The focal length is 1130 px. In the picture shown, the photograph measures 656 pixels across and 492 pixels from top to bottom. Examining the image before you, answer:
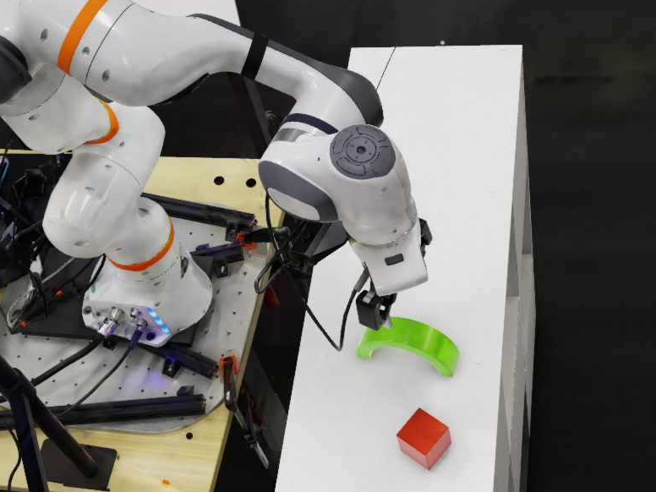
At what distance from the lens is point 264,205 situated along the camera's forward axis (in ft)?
6.706

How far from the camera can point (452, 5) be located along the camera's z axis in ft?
10.771

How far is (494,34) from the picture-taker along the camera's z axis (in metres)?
3.189

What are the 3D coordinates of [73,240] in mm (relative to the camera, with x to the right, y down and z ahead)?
(-350, -7, 1561)

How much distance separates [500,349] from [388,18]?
1.889m

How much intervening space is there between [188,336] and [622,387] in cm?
111.5

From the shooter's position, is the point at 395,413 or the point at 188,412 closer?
the point at 395,413

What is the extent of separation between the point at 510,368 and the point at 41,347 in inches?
31.59

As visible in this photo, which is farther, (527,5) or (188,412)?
(527,5)

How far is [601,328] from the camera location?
2.605 meters

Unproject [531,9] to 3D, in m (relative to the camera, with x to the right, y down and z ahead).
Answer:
(0.579, -0.673, 3.216)

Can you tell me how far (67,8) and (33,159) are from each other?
98.6cm

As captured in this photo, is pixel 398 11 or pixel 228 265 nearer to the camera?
pixel 228 265

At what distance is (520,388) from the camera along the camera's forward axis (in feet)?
6.843

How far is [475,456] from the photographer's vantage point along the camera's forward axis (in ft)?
4.966

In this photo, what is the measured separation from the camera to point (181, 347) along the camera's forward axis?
73.37 inches

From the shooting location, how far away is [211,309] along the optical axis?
6.316 feet

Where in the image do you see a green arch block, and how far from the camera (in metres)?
(422, 345), 1.551 metres

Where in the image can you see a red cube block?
(416, 433)
